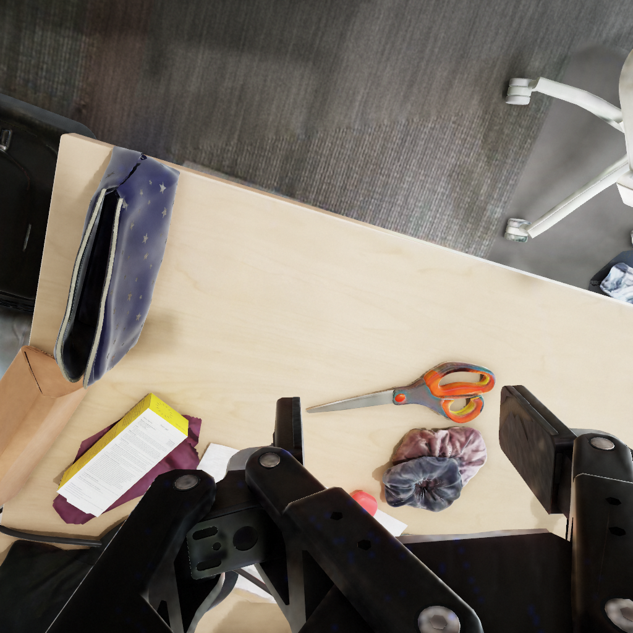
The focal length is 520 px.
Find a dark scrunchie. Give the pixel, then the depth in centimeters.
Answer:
[439, 475], 60.6 centimeters

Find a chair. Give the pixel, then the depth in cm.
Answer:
(607,178), 119.9 cm

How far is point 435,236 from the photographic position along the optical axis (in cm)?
133.5

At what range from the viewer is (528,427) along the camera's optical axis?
14.5 cm

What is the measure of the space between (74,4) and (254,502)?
1224mm

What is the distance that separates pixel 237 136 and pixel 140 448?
0.842 meters

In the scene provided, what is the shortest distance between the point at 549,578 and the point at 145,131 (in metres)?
1.214

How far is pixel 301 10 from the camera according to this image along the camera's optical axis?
3.625 ft

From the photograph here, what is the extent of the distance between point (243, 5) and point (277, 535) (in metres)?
1.197

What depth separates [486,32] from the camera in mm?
1180

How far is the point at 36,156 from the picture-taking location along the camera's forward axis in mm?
925

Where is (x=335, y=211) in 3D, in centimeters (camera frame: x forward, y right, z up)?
(127.0, 4.6, 25.4)

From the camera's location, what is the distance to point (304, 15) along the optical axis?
3.638 feet

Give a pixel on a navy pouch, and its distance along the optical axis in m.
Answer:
[128,229], 0.379 m

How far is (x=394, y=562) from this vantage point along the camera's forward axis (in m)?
0.080

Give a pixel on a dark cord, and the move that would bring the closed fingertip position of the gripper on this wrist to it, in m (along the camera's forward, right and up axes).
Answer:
(21, 535), offset (0.390, -0.342, -0.203)

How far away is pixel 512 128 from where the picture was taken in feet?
4.158

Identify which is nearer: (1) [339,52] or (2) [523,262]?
(1) [339,52]

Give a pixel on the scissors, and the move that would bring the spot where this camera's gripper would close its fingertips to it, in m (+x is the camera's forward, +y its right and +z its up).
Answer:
(422, 387), offset (0.405, 0.090, -0.047)

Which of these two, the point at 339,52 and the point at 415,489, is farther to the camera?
the point at 339,52

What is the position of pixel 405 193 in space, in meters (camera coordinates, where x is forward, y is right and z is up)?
(1.282, 0.217, 0.301)

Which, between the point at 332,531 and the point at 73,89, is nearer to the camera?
the point at 332,531
